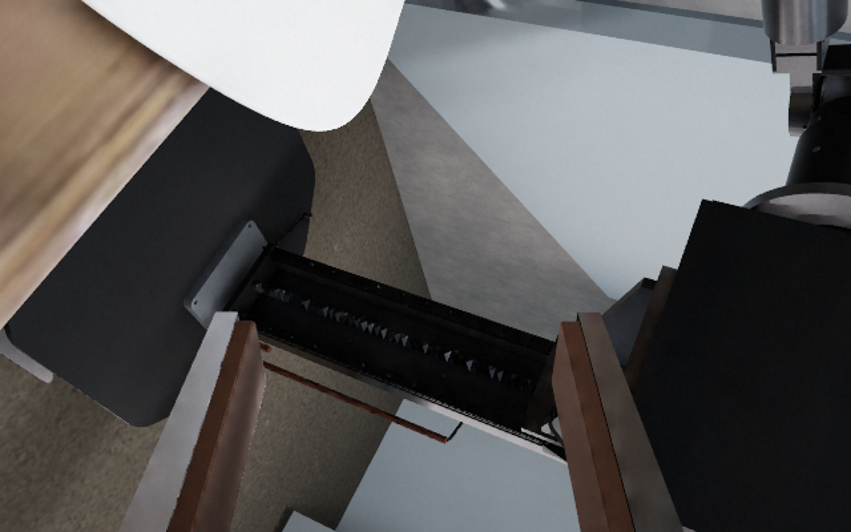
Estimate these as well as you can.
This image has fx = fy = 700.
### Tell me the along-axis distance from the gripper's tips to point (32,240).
3.8 centimeters

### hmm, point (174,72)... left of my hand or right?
left

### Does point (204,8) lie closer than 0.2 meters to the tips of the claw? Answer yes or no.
yes

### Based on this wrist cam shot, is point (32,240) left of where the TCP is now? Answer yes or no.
yes

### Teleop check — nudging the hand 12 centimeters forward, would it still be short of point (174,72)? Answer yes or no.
no

